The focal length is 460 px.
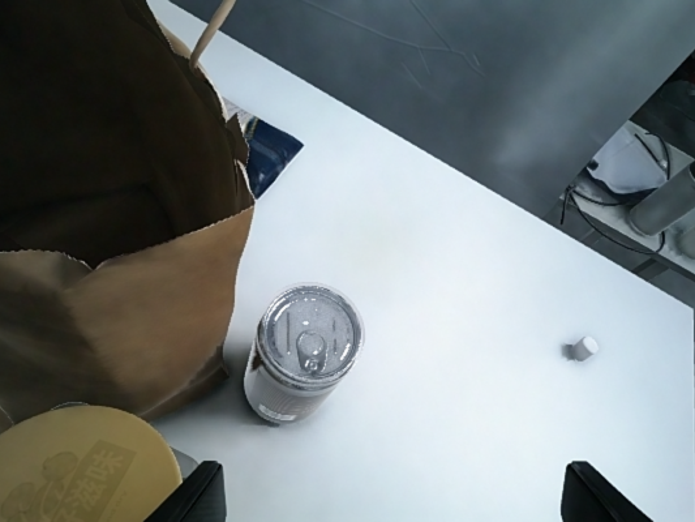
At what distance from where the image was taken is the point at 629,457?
1.494 ft

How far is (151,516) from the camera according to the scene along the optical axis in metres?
0.12

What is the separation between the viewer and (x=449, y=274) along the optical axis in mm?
515

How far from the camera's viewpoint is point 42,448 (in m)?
0.21

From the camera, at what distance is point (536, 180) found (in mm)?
830

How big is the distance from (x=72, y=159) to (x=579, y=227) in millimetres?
1788

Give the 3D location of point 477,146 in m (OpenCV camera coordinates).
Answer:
(0.248, -0.216, 0.859)

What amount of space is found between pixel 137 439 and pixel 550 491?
1.218 feet

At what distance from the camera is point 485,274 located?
529mm

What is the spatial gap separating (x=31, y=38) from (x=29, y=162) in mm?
110

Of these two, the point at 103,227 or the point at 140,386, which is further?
the point at 103,227

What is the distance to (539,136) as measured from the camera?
0.78m

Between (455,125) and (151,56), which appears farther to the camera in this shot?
(455,125)

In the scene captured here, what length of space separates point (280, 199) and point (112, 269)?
35.7 centimetres

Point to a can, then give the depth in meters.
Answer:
[310,324], 0.309 meters

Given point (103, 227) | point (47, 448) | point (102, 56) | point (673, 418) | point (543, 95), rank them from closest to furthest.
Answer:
point (47, 448) < point (102, 56) < point (103, 227) < point (673, 418) < point (543, 95)

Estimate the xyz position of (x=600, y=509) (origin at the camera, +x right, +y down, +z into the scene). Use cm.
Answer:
(6.6, 6.5, 11.7)

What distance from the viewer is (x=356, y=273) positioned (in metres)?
0.48
